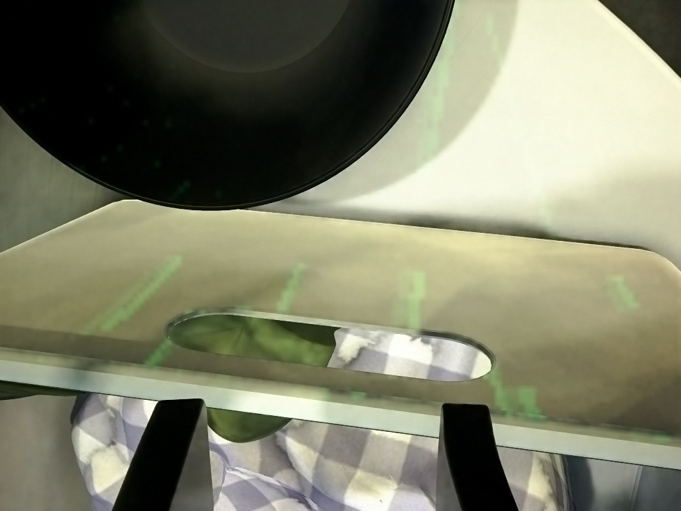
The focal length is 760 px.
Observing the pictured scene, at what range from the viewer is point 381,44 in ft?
0.93

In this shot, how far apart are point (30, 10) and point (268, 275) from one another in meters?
0.13

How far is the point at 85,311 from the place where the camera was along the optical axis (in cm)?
21.9

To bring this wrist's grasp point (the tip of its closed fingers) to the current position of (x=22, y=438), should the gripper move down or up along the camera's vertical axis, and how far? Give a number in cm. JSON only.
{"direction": "down", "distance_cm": 4.5}

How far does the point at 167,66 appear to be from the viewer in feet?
1.01

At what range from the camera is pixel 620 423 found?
7.11 inches

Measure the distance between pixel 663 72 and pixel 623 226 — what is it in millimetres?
63

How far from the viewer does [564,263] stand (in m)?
0.29

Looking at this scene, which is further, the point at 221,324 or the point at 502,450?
the point at 502,450

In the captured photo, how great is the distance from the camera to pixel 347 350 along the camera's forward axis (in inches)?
11.47

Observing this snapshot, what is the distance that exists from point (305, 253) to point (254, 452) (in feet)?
0.27

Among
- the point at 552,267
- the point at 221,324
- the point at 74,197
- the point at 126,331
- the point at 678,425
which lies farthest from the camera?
the point at 74,197

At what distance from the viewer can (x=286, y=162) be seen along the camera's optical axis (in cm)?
27.9

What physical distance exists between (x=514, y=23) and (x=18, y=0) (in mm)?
183

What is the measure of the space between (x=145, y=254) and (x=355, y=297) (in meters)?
0.08

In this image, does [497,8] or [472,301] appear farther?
[497,8]

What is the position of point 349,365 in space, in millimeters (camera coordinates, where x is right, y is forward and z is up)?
(3, 294, -42)

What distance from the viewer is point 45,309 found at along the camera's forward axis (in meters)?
0.22

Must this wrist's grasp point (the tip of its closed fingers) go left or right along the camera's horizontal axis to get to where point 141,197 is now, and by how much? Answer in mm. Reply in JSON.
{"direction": "left", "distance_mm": 65}

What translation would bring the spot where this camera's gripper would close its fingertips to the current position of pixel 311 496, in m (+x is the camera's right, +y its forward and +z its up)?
(-0.008, 0.175, -0.063)

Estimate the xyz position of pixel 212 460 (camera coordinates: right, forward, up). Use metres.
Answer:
(-0.060, 0.355, -0.095)

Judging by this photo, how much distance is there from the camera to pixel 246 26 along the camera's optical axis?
30.1 cm

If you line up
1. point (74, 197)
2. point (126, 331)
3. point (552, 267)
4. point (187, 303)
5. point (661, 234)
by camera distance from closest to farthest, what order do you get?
1. point (126, 331)
2. point (187, 303)
3. point (552, 267)
4. point (661, 234)
5. point (74, 197)

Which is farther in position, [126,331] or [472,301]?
[472,301]

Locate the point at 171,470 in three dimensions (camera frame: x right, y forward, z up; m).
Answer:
(-0.021, 0.097, -0.027)

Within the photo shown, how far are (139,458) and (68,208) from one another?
0.879 feet

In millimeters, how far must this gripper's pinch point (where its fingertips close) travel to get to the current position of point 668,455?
90
